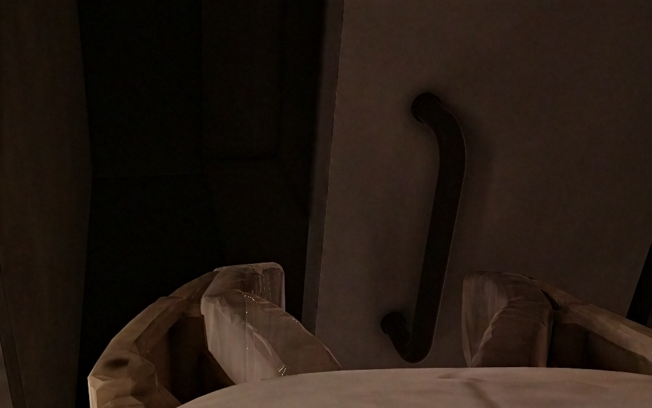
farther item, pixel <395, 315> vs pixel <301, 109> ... Pixel <301, 109>
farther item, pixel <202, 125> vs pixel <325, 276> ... Pixel <202, 125>
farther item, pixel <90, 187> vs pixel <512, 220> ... Pixel <90, 187>
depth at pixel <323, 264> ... 247 millimetres
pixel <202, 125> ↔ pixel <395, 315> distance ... 632 millimetres
